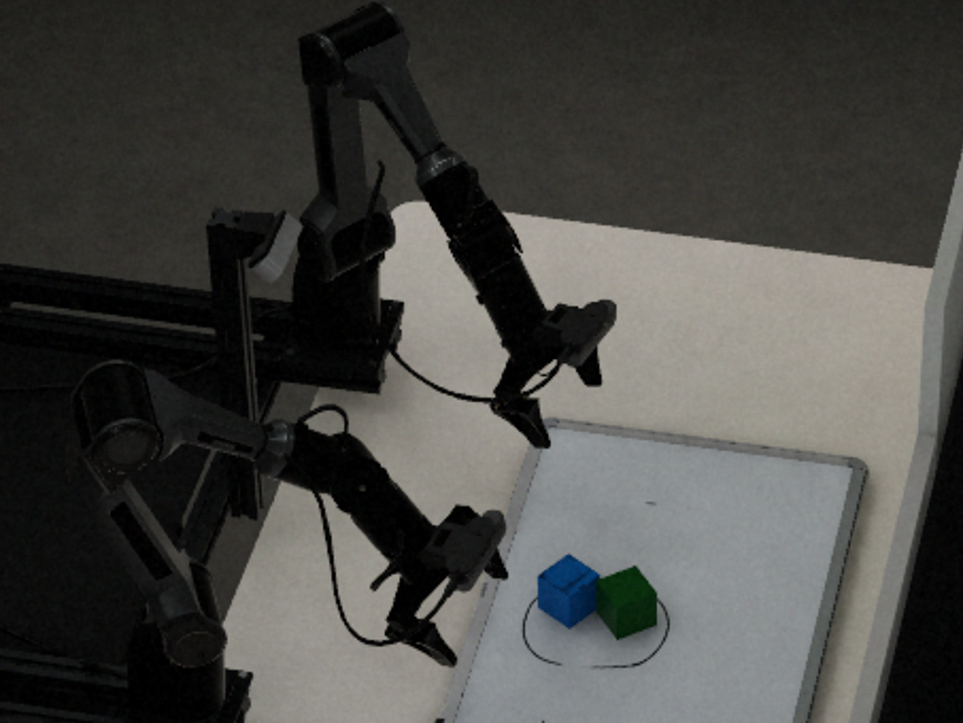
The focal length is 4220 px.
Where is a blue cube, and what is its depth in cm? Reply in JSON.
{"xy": [562, 590], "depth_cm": 441.1}
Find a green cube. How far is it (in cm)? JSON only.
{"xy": [621, 594], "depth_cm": 440.6}
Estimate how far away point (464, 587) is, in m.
4.101
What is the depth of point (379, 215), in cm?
460.4
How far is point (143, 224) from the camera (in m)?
6.144
